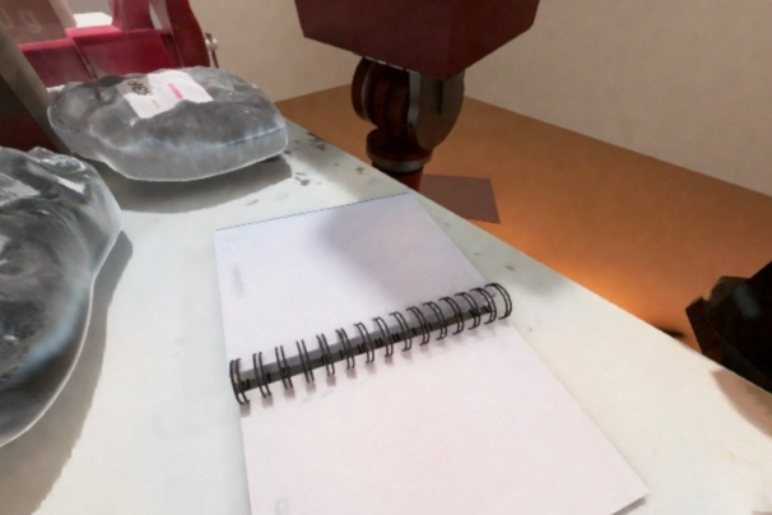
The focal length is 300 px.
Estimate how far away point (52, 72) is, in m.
0.500
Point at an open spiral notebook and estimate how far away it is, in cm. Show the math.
Pixel: (456, 425)
Edges: (244, 455), (567, 393)
Size in pixels = sqrt((567 - 244)^2 + (455 - 393)^2) = 329 px
True size: about 19.5 cm
Distance = focal length * true size / size in pixels = 300 * 19.5 / 329 = 17.8 cm
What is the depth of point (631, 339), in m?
0.219
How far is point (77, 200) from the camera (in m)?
0.215
